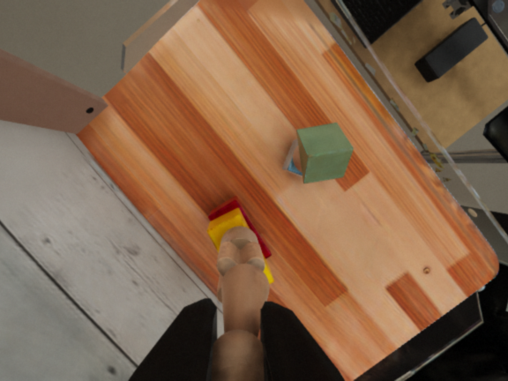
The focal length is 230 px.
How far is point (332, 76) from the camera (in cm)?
22.1
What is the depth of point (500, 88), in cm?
57.8
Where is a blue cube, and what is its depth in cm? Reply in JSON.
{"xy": [287, 166], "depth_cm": 20.5}
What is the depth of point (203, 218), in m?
0.236
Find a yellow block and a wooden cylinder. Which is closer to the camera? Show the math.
Yellow block: at (220, 227), depth ≈ 17.7 cm
Wooden cylinder: at (238, 236), depth ≈ 15.0 cm
Depths: 15.0 < 17.7
Answer: wooden cylinder
